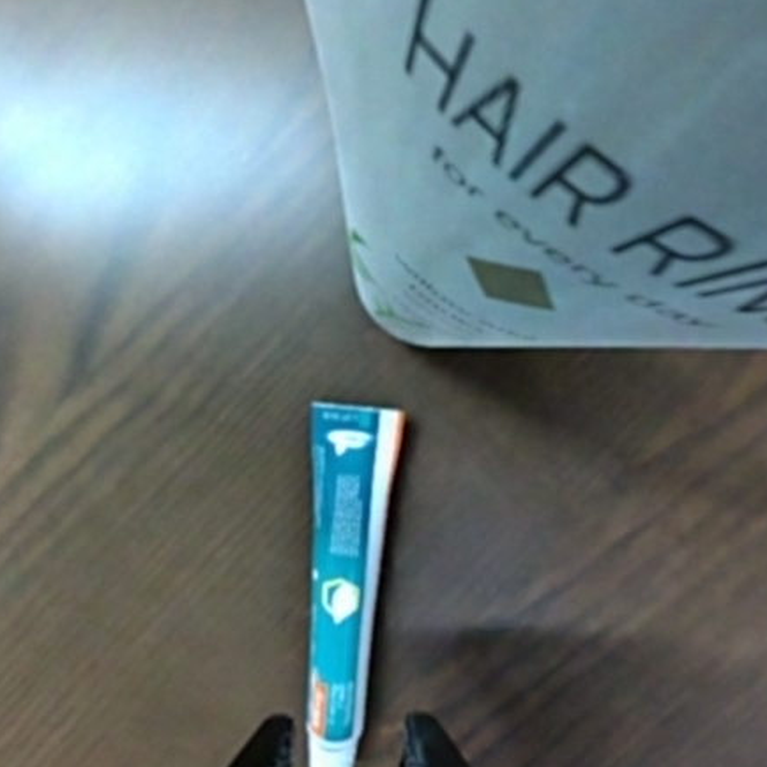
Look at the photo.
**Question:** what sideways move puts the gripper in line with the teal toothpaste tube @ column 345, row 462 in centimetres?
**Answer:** Left by 0.3cm

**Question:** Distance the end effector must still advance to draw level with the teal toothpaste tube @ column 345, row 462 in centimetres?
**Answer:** ~6.2cm

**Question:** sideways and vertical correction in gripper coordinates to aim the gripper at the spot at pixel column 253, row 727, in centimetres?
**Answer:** Left by 4.2cm and down by 7.5cm

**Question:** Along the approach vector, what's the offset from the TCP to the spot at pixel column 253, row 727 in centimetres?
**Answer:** ~8.1cm

